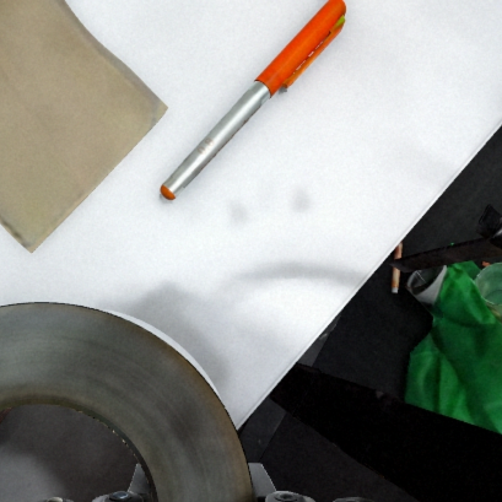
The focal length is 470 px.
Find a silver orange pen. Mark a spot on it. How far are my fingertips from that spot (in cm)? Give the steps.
Where the fingertips would meet: at (198, 489), depth ≈ 18.4 cm
Silver orange pen: at (174, 182), depth ≈ 23.5 cm
Ahead = object depth - fingertip depth = 23.5 - 18.4 = 5.1 cm
Right of the fingertips ≈ -1.0 cm
Down from the fingertips ≈ -13.2 cm
Distance = √(ahead² + right² + down²) = √(5.1² + (-1.0)² + (-13.2)²) = 14.2 cm
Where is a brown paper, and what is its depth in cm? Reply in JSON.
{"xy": [44, 140], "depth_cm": 24.2}
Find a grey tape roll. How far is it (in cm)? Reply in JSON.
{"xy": [37, 355], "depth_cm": 16.2}
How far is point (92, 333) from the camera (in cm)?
16.1
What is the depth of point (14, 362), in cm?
16.1
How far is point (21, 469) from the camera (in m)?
0.235
